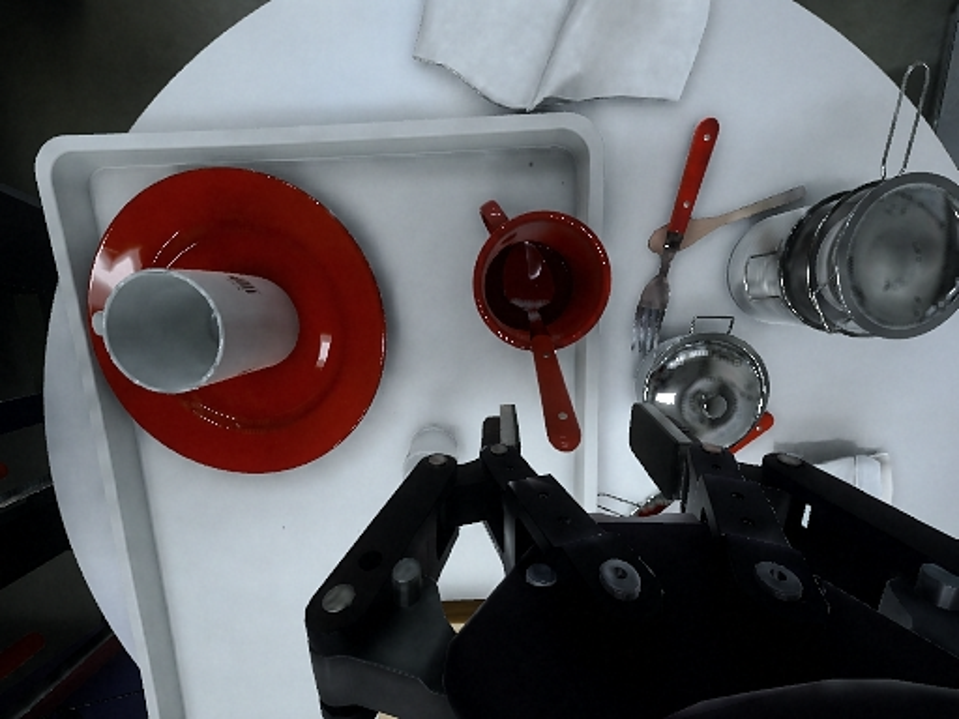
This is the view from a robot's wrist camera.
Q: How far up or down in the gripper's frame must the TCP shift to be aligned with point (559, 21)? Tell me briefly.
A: The gripper should go 23.2 cm up.
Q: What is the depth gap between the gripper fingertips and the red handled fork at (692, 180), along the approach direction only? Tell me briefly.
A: 18.3 cm along the approach axis.
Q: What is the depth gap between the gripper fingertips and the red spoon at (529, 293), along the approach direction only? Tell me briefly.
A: 16.2 cm along the approach axis.
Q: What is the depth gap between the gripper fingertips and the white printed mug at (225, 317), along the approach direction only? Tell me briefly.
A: 8.9 cm along the approach axis.
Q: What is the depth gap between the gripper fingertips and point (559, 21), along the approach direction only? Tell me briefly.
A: 18.9 cm along the approach axis.
